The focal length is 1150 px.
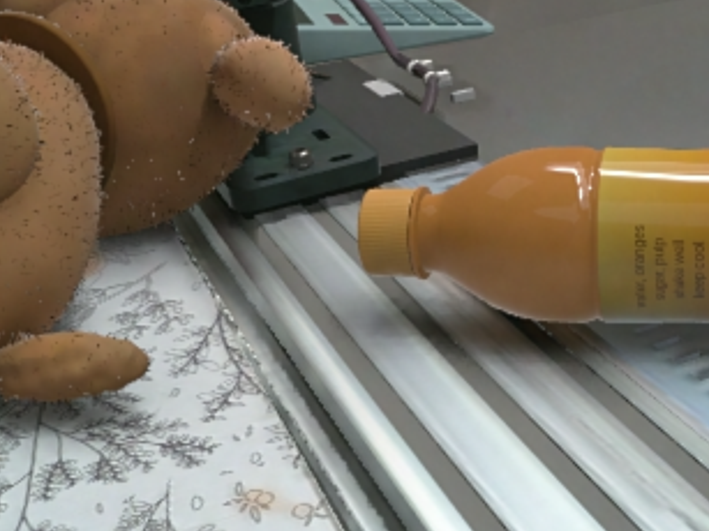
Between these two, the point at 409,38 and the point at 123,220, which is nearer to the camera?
the point at 123,220

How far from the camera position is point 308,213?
0.510 meters

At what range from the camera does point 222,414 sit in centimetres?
36.8

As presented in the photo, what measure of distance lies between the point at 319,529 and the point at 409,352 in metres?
0.095

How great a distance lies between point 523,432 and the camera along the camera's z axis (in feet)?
1.131

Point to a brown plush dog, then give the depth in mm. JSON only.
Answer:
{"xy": [132, 128], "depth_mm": 450}

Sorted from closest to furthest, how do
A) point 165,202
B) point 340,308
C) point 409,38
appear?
point 340,308, point 165,202, point 409,38

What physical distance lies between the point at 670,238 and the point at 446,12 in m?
0.443

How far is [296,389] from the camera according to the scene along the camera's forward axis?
407 mm

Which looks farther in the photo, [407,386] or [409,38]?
[409,38]

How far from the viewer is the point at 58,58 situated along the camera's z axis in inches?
17.53

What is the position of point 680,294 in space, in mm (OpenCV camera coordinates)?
(101, 9, 353)

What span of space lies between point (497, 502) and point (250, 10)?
0.307m

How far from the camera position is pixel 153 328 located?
42.5 cm

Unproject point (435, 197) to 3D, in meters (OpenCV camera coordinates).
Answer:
(0.028, -0.023, 0.392)

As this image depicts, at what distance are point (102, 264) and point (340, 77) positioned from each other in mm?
231

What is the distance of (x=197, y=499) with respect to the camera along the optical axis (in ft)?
1.082

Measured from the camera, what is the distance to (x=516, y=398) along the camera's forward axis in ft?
1.178
